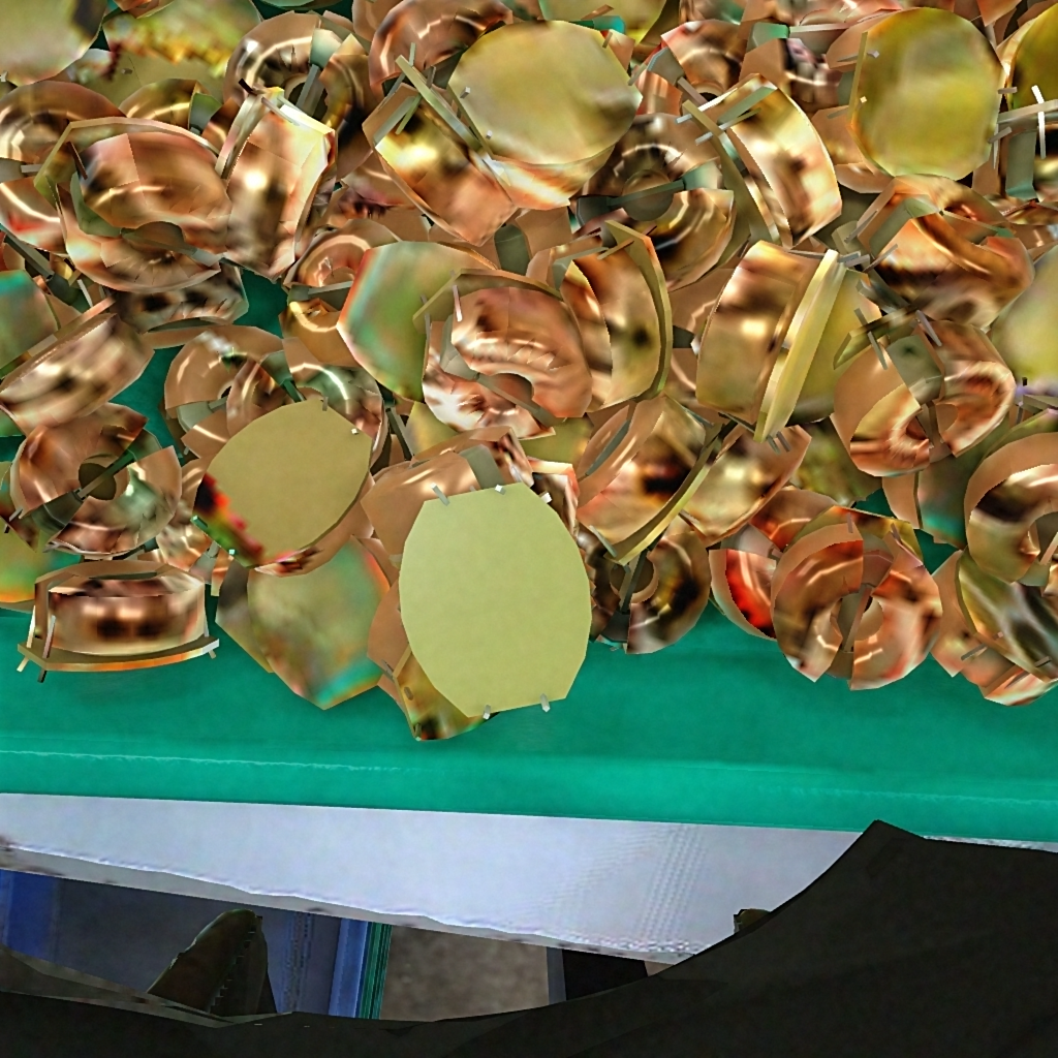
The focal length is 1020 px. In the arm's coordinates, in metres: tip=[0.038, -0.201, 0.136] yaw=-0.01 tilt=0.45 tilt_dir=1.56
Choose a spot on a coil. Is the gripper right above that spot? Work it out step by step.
Coil: pixel (468, 601)
Spot straight below the gripper: (509, 777)
Gap right in the image ≈ -0.006 m
Gap up in the image ≈ 0.032 m
Image right, in the arm's axes = (cos(yaw), sin(yaw)) = (cos(-0.01), sin(-0.01)) = (1.000, -0.010)
Image up, in the arm's axes = (-sin(yaw), cos(yaw)) = (0.010, 1.000)
Move = gap right × image right + gap up × image up = -0.006 × (1.000, -0.010) + 0.032 × (0.010, 1.000) = (-0.006, 0.032) m
New position = tip + move = (0.038, -0.201) + (-0.006, 0.032) = (0.032, -0.169) m
Length of the move = √((-0.006)² + 0.032²) = 0.033 m
Lined up (within 0.02 m)? 0.033 ≥ 0.02, so no
